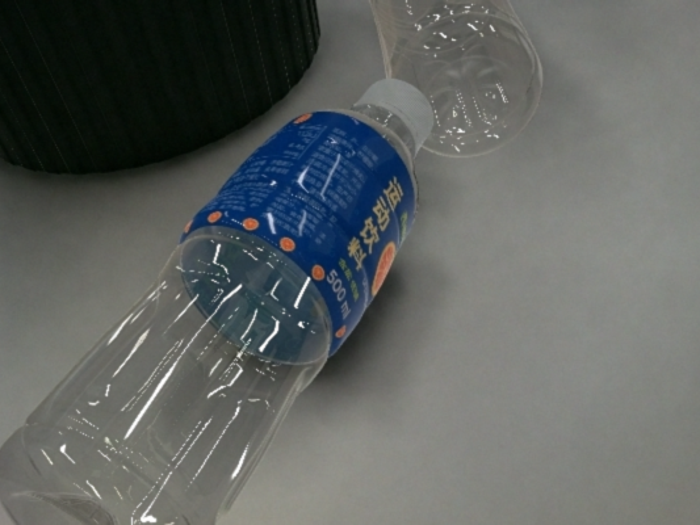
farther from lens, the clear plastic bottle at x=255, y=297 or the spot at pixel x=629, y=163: the spot at pixel x=629, y=163
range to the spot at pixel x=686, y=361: 13.3 inches
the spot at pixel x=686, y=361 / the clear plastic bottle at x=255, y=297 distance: 5.5 inches
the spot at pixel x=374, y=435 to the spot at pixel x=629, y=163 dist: 6.4 inches
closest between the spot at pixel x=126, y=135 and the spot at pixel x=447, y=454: the spot at pixel x=447, y=454
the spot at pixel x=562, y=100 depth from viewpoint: 18.1 inches
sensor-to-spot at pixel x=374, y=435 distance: 13.4 inches
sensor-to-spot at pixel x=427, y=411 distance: 13.5 inches
